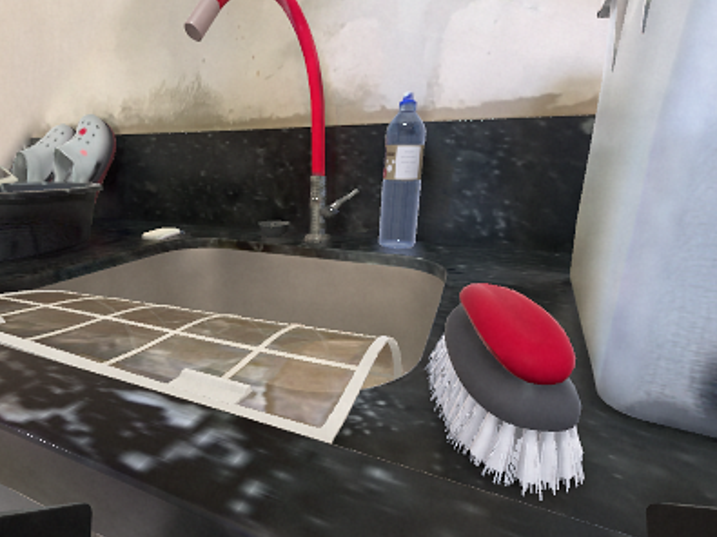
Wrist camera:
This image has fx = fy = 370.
Compared with the red gooseneck tap near [318, 200], is the grey clog near [98, 142] farther from the camera?
Answer:
yep
the depth at the clear plastic bottle near [394, 204] (m)? Digits only.
Answer:
0.598
Camera-to-point at [605, 376] range (m)? Digits only.
Answer:
0.228
I'm trying to tell which is farther from the camera, the point at [634, 263] or the point at [333, 131].
Answer:
point at [333, 131]
is the point at [471, 214] more distant from the lens than the point at [244, 202]
Answer:
nope
Which of these is closer to the viewer: the point at [78, 447] or the point at [189, 29]?
Answer:
point at [78, 447]
Any idea how far the grey clog near [98, 142] is from the point at [333, 131] (m)? Digits only.
Answer:
0.532
Between the point at [189, 29] and the red gooseneck tap near [318, 200], how far is it (m)? Digits only.
Answer:
0.294
